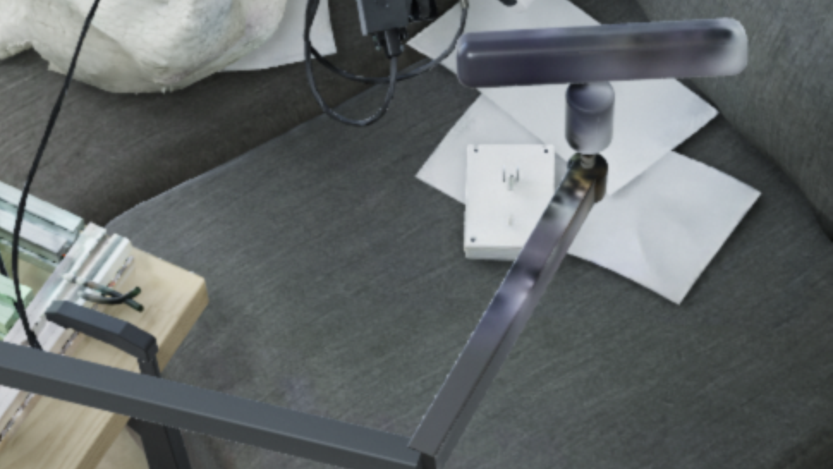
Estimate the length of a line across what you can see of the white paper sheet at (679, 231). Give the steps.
True size ≈ 11.1 cm
Edge pixels: (613, 193), (716, 252)
Size in pixels = √((716 − 613)² + (252 − 193)²) = 119 px
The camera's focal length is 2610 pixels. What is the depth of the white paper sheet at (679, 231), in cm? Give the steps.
Depth = focal length × true size ÷ size in pixels = 2610 × 11.1 ÷ 119 = 243.5 cm
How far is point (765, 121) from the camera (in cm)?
234.5
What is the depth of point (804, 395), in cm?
225.3
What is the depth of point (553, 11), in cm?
252.8
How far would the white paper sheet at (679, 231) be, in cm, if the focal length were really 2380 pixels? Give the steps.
Depth = focal length × true size ÷ size in pixels = 2380 × 11.1 ÷ 119 = 222.0 cm
